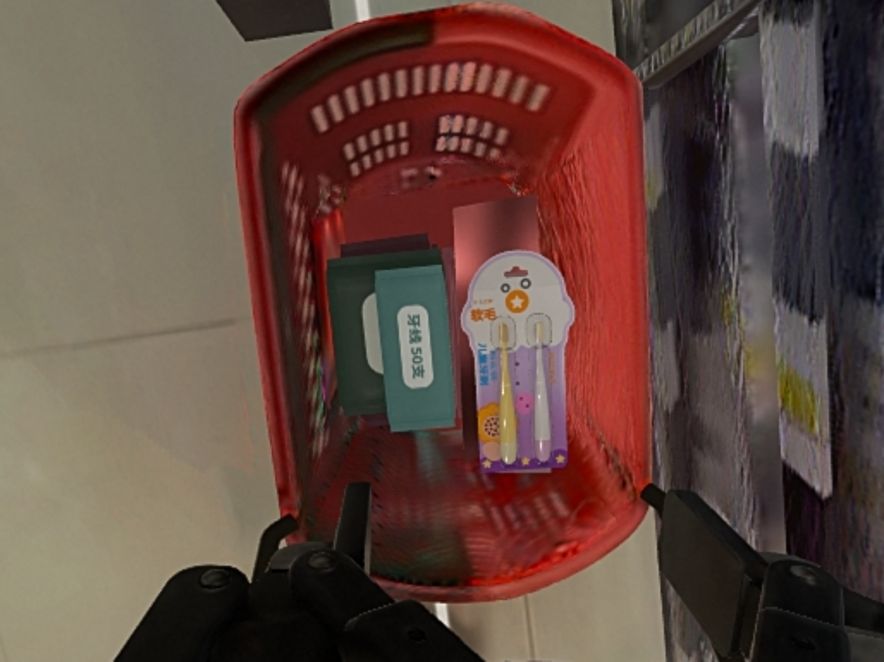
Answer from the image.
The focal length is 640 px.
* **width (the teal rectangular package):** 71mm
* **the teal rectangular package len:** 170mm
